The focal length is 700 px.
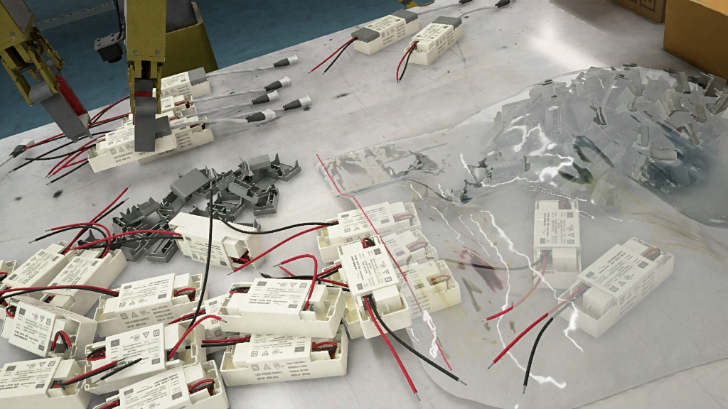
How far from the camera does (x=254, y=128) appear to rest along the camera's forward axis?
0.950 m

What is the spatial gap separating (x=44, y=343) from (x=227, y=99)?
498mm

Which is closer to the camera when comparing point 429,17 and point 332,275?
point 332,275

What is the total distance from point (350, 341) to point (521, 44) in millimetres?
584

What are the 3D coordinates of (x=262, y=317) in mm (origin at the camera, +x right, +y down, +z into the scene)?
(-83, 93, 578)

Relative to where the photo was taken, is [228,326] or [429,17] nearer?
[228,326]

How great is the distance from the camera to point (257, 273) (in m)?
0.703

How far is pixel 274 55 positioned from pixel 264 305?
0.647 metres

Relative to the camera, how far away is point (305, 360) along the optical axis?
567 millimetres

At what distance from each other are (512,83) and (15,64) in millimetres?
591

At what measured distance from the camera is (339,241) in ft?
2.257

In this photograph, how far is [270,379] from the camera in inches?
22.95

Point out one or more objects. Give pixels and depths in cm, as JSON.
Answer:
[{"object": "white cable", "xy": [272, 96], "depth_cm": 100.1}, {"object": "heaped led driver", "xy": [265, 364], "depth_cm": 57.2}]

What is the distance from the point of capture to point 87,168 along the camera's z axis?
941mm

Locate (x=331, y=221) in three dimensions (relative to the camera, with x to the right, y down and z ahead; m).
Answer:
(-0.033, 0.018, 0.711)

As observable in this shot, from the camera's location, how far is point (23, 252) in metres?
0.808

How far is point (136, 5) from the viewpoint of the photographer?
0.739 metres

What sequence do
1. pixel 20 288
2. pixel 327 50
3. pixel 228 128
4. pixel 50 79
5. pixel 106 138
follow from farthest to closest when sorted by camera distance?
pixel 327 50 → pixel 228 128 → pixel 106 138 → pixel 50 79 → pixel 20 288
